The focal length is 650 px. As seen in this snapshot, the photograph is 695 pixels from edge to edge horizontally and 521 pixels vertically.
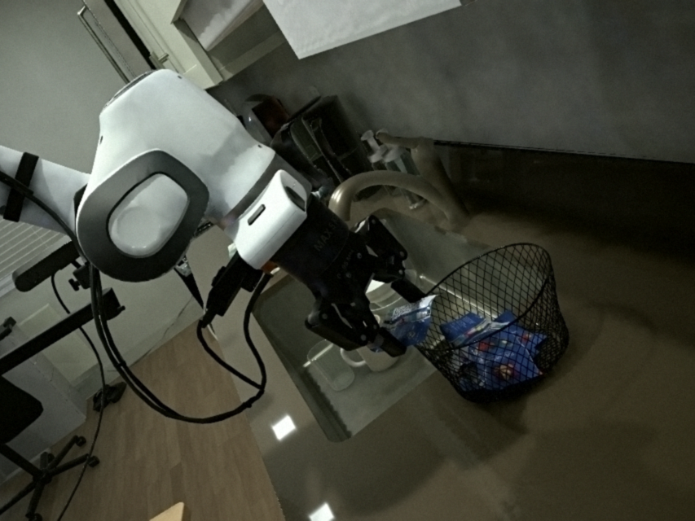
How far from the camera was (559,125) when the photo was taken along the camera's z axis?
3.105 feet

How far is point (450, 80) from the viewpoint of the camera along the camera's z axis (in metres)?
1.158

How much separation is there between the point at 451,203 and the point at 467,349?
492 millimetres

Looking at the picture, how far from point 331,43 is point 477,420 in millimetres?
453

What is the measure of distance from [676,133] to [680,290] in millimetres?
182

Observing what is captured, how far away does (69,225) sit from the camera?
0.629 meters

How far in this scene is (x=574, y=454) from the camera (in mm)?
631

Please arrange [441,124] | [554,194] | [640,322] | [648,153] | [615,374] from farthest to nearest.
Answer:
1. [441,124]
2. [554,194]
3. [648,153]
4. [640,322]
5. [615,374]

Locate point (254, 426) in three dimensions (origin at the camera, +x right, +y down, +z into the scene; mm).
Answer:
(-147, 263, 1024)

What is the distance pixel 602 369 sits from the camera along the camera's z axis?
2.311 feet

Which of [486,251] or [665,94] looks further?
[486,251]

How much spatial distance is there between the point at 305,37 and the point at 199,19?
2.245 feet

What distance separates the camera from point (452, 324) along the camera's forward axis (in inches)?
32.38

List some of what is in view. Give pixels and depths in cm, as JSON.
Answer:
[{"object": "glass", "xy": [326, 366], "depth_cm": 137.8}, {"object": "blue sachet", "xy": [414, 328], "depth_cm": 64.8}, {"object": "black basket", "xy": [549, 368], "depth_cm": 74.5}]

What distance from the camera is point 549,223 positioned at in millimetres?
1041

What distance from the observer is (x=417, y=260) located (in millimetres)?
1623

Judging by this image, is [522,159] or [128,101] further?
[522,159]

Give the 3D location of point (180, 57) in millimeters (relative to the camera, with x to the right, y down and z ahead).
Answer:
(-441, -537, 1717)
